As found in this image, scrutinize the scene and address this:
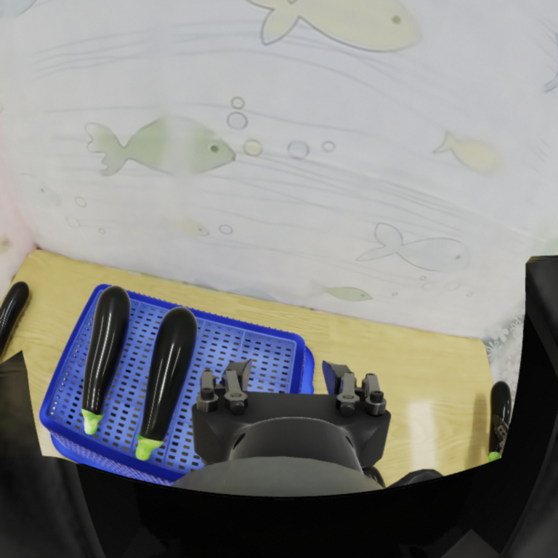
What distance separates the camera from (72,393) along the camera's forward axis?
0.237m

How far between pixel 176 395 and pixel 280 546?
10.41 inches

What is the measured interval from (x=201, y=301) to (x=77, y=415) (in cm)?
26.6

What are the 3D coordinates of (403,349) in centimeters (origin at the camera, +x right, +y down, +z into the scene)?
(22.2, 12.5, 46.9)

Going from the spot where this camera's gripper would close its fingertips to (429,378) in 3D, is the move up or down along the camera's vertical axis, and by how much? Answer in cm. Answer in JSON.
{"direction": "down", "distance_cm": 10.6}

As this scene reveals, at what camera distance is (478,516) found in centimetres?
1.3

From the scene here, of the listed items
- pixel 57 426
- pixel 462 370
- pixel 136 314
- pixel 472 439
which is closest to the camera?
pixel 57 426

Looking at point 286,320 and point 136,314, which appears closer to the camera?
point 136,314

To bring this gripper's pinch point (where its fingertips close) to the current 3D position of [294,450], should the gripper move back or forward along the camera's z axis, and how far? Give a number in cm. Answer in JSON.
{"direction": "back", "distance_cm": 16.2}

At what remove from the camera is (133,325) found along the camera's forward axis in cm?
30.1

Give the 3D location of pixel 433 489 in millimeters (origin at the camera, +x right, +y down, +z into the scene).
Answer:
(10, 14, 14)

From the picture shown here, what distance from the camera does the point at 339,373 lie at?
0.181m

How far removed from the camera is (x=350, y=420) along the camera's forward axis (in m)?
0.113

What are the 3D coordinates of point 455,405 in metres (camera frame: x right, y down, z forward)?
(0.321, 0.229, 0.417)

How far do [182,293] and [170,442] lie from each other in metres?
0.261

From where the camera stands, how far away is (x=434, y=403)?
41.5 centimetres

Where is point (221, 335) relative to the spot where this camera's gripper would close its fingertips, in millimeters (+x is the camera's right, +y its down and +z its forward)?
(-72, -7, 83)

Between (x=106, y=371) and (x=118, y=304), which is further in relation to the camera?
(x=118, y=304)

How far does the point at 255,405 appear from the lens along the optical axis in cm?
12.6

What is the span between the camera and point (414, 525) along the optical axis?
0.013 m

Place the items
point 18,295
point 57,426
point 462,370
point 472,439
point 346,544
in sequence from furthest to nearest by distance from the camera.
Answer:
point 462,370
point 472,439
point 18,295
point 57,426
point 346,544

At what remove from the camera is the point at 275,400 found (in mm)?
133

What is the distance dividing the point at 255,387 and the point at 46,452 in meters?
0.332

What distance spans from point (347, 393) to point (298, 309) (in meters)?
0.351

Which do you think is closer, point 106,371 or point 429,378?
point 106,371

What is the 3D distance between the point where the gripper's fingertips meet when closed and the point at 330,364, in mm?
44
